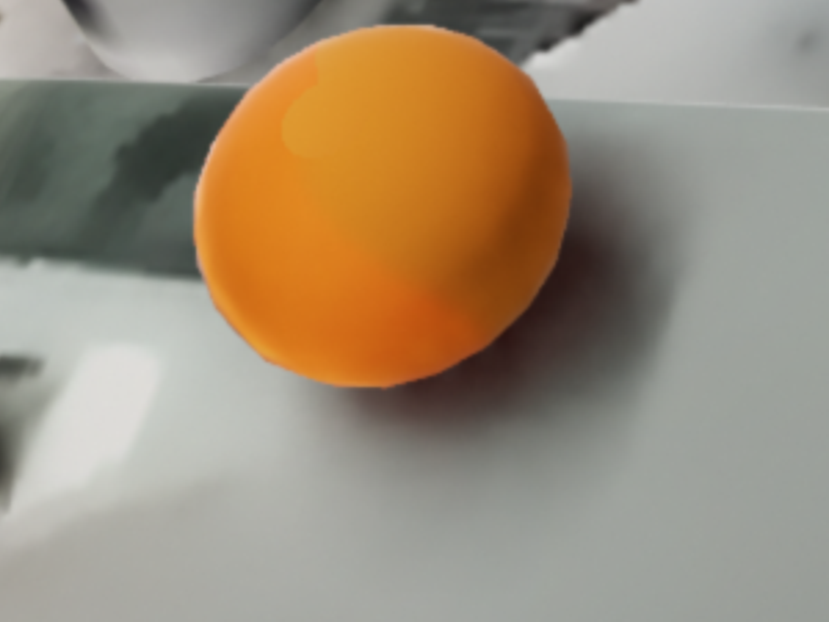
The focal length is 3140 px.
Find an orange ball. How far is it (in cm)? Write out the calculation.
Pixel: (385, 197)
Edges: (213, 299), (549, 112)
Size in pixels = √((549 - 213)² + (299 - 112)²) = 385 px
Real size ≈ 3.3 cm
Distance from the camera = focal length × real size / size in pixels = 3140 × 3.3 / 385 = 26.9 cm
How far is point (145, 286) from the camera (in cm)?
29.5
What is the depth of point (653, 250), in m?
0.27
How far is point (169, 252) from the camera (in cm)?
29.7
